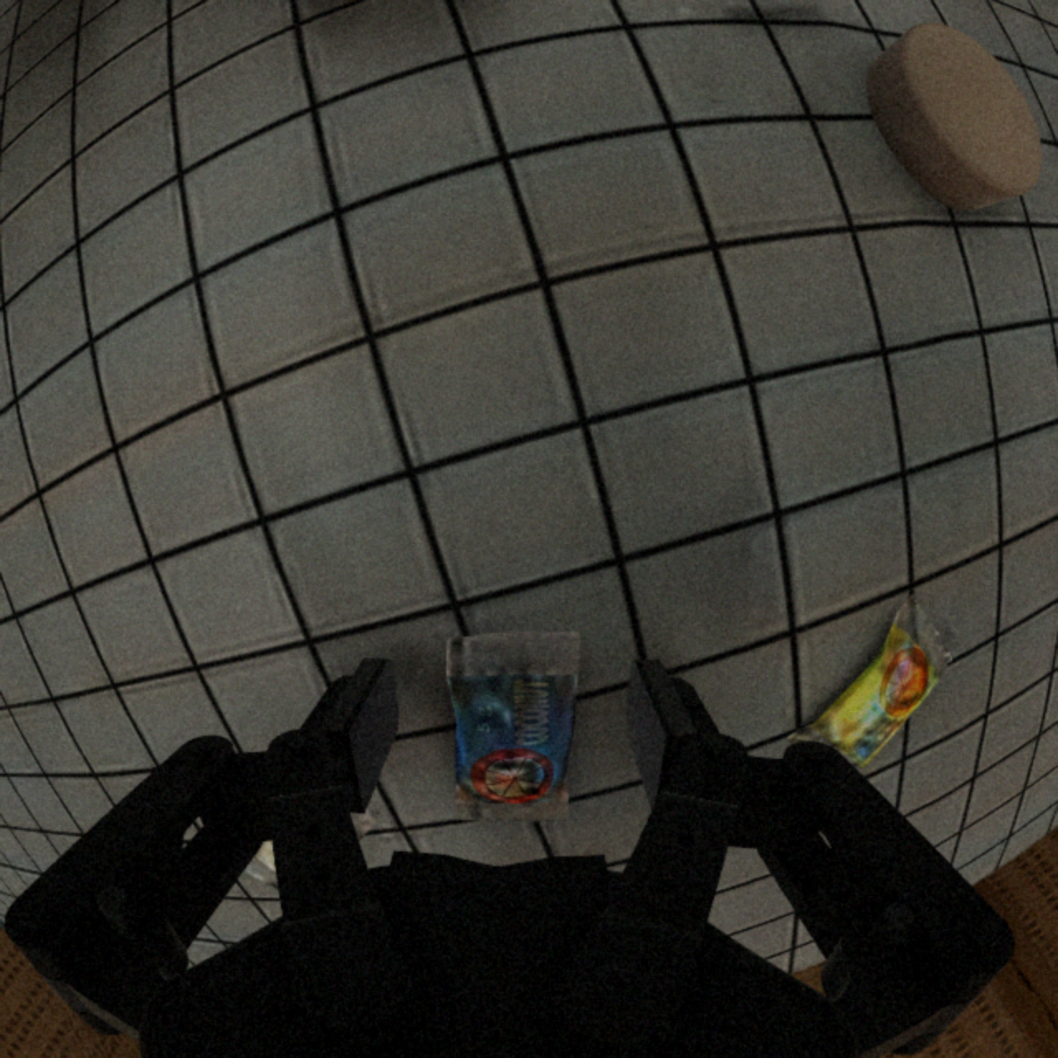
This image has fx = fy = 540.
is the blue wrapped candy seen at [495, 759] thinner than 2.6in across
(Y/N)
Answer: Y
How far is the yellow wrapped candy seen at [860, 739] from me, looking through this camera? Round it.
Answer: ~6in
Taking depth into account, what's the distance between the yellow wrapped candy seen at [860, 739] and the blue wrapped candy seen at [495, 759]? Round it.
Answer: ~5in
